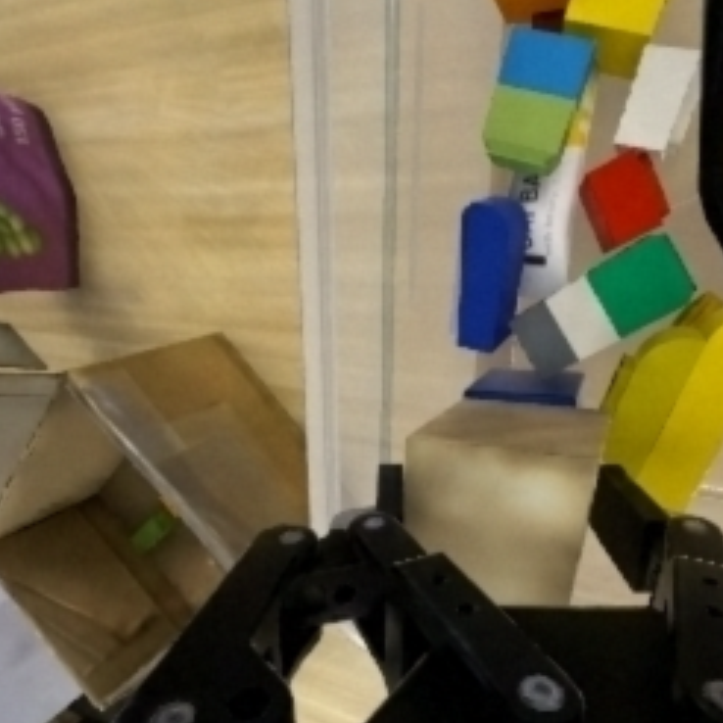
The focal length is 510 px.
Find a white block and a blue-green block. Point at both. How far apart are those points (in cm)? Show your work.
White block: pixel (642, 121), depth ≈ 19.3 cm
Blue-green block: pixel (559, 63), depth ≈ 19.2 cm
Difference across the image ≈ 3.8 cm
Depth difference = 19.3 − 19.2 = 0.1 cm
Total distance = √(difference across the image² + depth difference²) = √(3.8² + 0.1²) = 3.8 cm
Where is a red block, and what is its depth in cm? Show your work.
Location: (630, 192)
Edges: (605, 163), (641, 234)
Apparent span = √((641 − 605)² + (234 − 163)²) = 80 px
Physical span ≈ 3.2 cm
Distance from the camera = focal length × physical span ÷ apparent span = 510 × 3.2 ÷ 80 = 20.4 cm
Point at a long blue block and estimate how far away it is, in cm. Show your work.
Location: (501, 251)
Edges: (490, 352), (496, 194)
Apparent span = √((496 − 490)² + (352 − 194)²) = 158 px
Physical span ≈ 6.8 cm
Distance from the camera = focal length × physical span ÷ apparent span = 510 × 6.8 ÷ 158 = 21.9 cm
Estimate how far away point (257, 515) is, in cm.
28.6
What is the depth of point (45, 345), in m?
0.437
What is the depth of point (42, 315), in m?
0.426
